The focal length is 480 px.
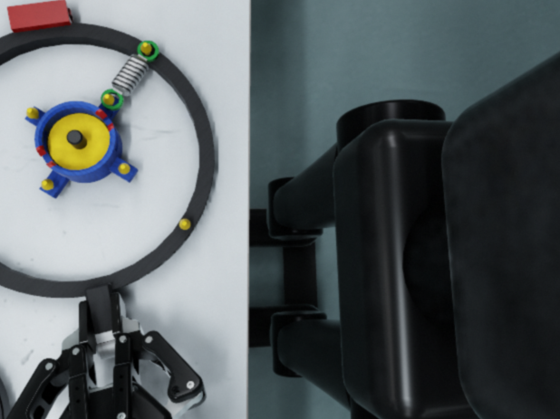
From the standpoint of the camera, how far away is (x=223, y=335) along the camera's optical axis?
0.407 metres

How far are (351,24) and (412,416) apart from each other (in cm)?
112.1

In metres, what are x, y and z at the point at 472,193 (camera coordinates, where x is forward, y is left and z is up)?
(0.264, -0.106, 0.009)

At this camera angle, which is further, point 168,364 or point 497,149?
point 168,364

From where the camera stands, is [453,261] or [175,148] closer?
[453,261]

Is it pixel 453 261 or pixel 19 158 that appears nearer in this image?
pixel 453 261

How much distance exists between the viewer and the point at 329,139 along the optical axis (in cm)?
123.0

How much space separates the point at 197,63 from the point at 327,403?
0.944 metres

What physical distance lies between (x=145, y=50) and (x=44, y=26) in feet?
0.281

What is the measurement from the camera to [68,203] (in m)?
0.402

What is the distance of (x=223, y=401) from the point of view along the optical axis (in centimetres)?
40.0

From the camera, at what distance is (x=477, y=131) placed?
0.260 m

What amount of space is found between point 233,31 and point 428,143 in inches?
8.02

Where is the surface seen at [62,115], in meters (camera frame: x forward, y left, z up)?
(0.389, 0.176, 0.076)

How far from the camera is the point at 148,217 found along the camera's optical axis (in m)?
0.410

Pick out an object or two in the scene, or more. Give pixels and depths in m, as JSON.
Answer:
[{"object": "housing", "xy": [40, 120], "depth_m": 0.375}, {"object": "spring", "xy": [130, 67], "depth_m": 0.401}, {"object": "ring", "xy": [106, 286], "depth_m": 0.378}]

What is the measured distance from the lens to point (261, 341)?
107.3cm

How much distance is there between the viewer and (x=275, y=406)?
1.126m
